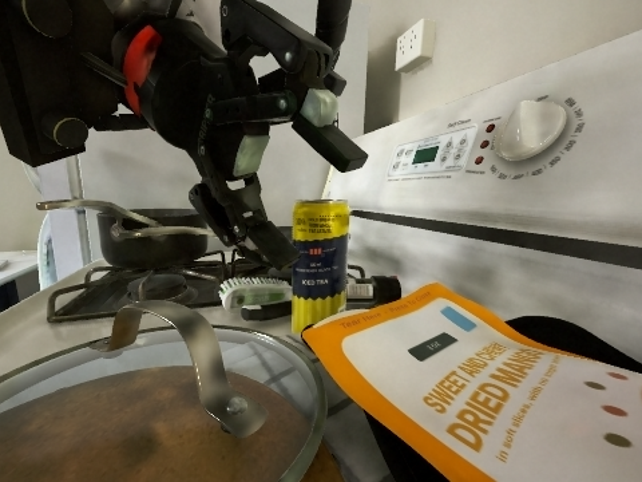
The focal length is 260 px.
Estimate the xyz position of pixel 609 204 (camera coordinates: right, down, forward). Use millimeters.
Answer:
(197, -26, 209)

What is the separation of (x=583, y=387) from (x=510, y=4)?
653 millimetres

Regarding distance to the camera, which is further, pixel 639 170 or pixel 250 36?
pixel 639 170

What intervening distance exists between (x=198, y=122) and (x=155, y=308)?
0.408 ft

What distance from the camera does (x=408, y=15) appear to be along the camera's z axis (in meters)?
0.732

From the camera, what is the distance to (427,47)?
25.64 inches

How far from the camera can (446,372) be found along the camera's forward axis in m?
0.135

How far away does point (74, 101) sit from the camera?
0.486ft

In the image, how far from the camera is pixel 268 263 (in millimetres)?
387

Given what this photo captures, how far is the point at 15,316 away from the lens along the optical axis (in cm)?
27.8

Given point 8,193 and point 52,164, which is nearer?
point 52,164

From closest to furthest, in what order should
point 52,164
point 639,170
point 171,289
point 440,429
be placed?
point 440,429 < point 639,170 < point 171,289 < point 52,164

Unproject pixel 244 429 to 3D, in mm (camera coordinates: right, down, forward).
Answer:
(-29, 68, 93)

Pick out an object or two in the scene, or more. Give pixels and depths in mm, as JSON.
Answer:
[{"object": "dark gray pan", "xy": [181, 230], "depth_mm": 275}, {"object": "oven knob", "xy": [530, 125], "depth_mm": 253}, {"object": "grate", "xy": [142, 291], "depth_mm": 315}]

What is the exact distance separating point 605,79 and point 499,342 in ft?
0.729

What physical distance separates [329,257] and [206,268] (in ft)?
1.271

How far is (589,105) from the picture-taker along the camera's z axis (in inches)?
9.27

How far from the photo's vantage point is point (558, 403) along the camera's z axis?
0.115 m
